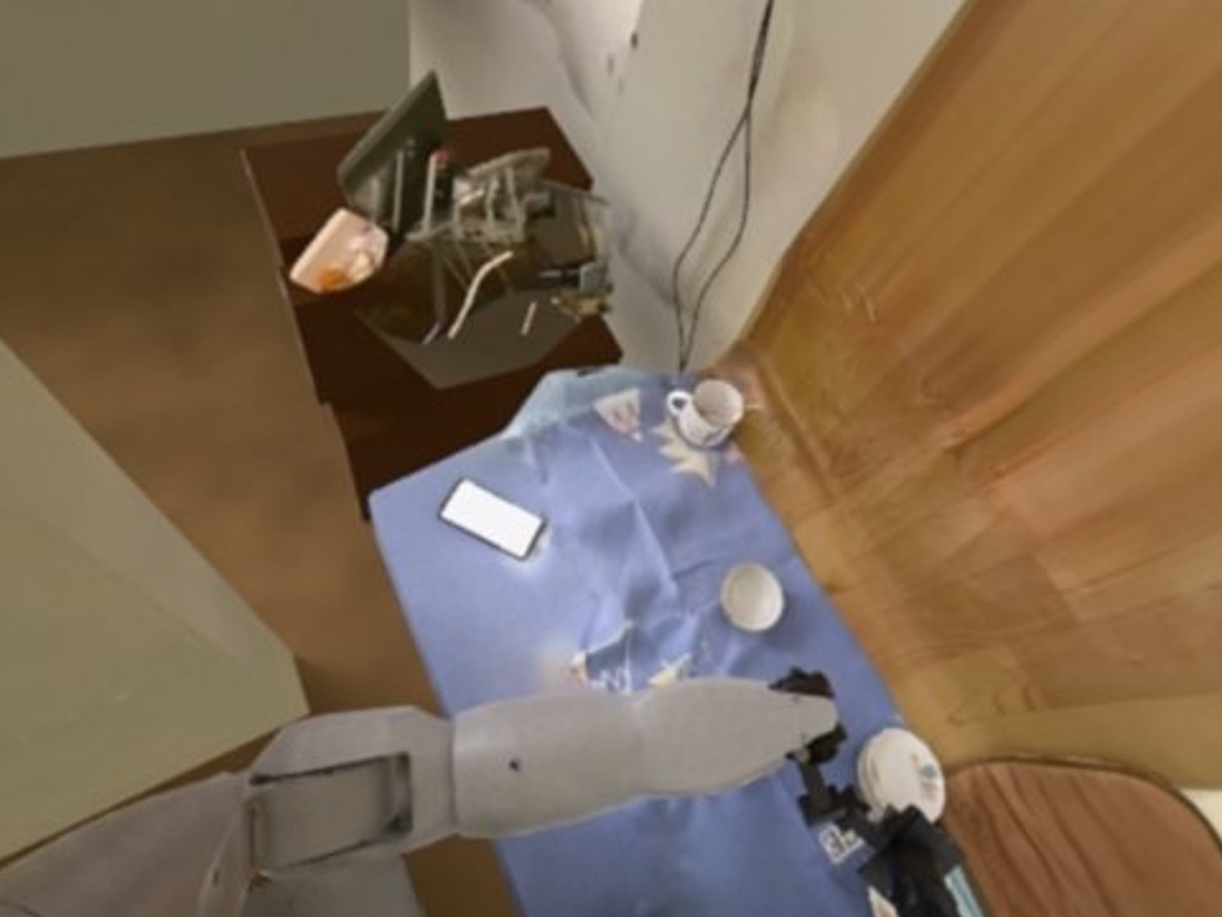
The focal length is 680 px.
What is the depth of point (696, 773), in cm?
56.6
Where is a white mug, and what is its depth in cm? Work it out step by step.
Position in the image: (729, 398)
Edge pixels: (680, 426), (740, 393)
Apparent size = sqrt((740 - 680)^2 + (426 - 393)^2) = 68 px
Real size: about 11.0 cm
Distance = focal length * real size / apparent size = 680 * 11.0 / 68 = 110.0 cm
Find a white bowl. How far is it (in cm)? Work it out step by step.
Position in the image: (754, 589)
Edge pixels: (728, 573), (776, 621)
Apparent size = sqrt((776 - 728)^2 + (621 - 573)^2) = 68 px
Real size: about 9.1 cm
Distance = focal length * real size / apparent size = 680 * 9.1 / 68 = 91.0 cm
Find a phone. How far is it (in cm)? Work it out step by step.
Position in the image: (479, 518)
Edge pixels: (446, 496), (536, 541)
Apparent size = sqrt((536 - 446)^2 + (541 - 496)^2) = 101 px
Real size: about 14.1 cm
Distance = focal length * real size / apparent size = 680 * 14.1 / 101 = 94.9 cm
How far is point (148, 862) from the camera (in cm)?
36.8
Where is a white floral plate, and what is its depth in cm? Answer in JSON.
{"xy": [915, 770], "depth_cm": 91.1}
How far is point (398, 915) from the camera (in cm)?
111.2
